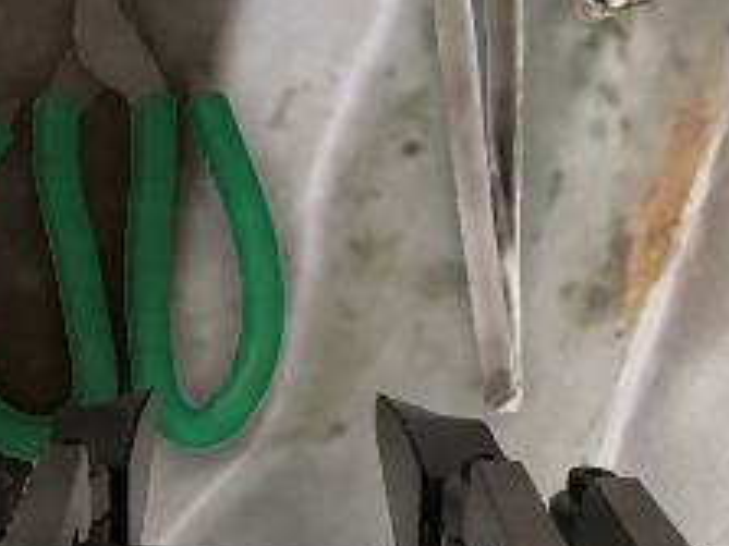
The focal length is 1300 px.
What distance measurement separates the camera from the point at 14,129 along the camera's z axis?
13.43 inches

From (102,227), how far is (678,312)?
0.539 feet

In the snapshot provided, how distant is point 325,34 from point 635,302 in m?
0.124

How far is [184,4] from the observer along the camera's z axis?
35.3 cm

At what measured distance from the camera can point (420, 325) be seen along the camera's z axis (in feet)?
1.269

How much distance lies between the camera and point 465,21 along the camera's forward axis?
0.376 metres

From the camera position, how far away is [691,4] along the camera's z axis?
403mm

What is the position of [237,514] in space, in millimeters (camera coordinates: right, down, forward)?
(-37, 69, 375)

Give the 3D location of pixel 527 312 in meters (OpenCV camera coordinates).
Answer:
(0.046, 0.011, 0.397)

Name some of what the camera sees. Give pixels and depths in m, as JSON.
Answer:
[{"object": "steel tweezers", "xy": [485, 204], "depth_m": 0.382}]

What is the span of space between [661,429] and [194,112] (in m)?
0.154

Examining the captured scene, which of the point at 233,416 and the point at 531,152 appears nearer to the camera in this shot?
the point at 233,416

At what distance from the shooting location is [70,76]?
33.9cm

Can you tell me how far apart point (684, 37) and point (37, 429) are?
22.0 cm

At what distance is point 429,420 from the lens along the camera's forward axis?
20.7 centimetres

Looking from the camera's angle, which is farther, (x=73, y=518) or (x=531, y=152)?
(x=531, y=152)

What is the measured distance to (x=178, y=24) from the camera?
35.3 cm
